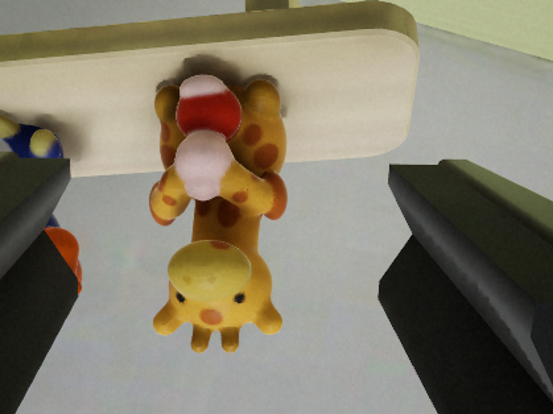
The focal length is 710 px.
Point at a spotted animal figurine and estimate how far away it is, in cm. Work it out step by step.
Location: (199, 135)
Edge pixels: (218, 79), (218, 330)
Size in pixels = 330 - 79 = 251 px
Actual size ~ 4.9 cm
Depth = focal length * actual size / size in pixels = 710 * 4.9 / 251 = 13.9 cm
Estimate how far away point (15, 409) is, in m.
0.077
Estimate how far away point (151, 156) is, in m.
0.178
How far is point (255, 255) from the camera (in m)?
0.141
